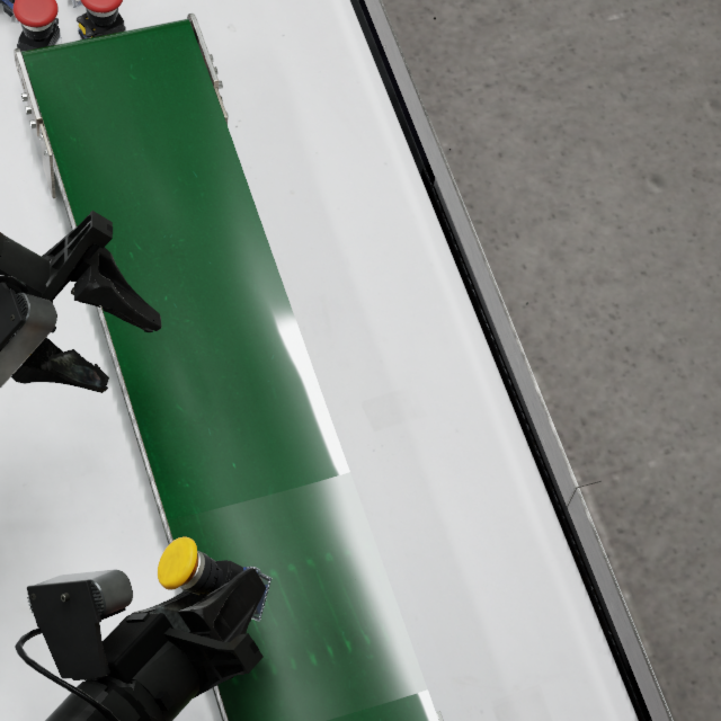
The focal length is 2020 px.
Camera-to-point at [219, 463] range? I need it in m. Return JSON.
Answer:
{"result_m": 1.52}
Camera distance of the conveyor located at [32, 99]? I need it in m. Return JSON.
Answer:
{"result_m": 1.65}
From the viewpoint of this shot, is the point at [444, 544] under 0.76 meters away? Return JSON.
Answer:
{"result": false}
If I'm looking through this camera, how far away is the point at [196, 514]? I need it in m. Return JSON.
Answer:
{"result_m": 1.50}
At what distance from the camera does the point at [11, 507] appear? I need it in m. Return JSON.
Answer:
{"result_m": 1.56}
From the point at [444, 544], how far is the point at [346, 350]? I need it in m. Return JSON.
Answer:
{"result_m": 0.18}
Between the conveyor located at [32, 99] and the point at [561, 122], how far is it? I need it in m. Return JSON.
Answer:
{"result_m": 0.43}
